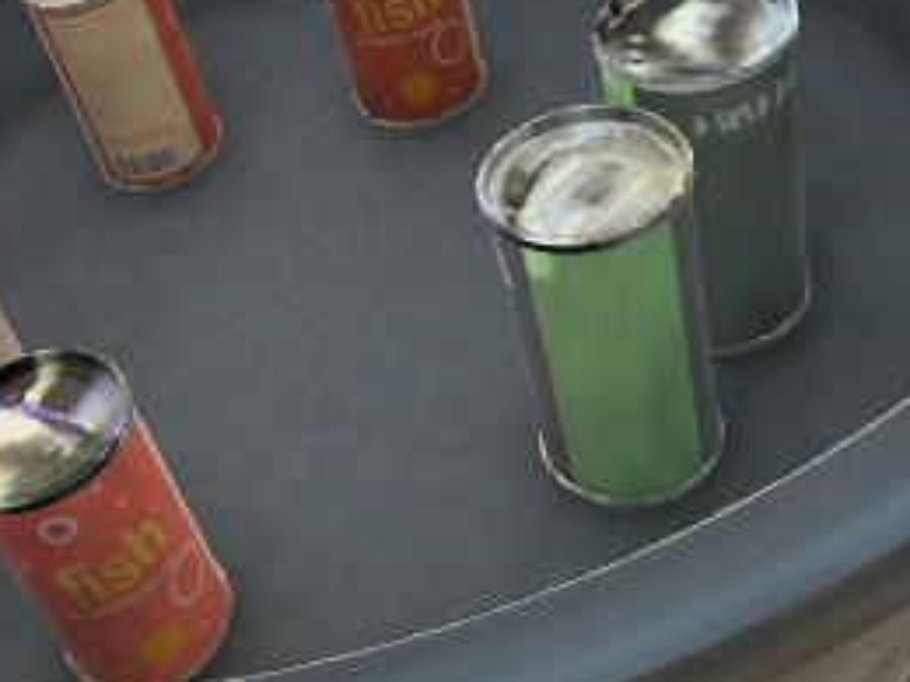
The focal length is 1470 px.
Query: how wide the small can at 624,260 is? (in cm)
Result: 4.6
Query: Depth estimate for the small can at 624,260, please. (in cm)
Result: 33.8
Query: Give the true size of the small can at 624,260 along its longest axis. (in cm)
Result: 11.2
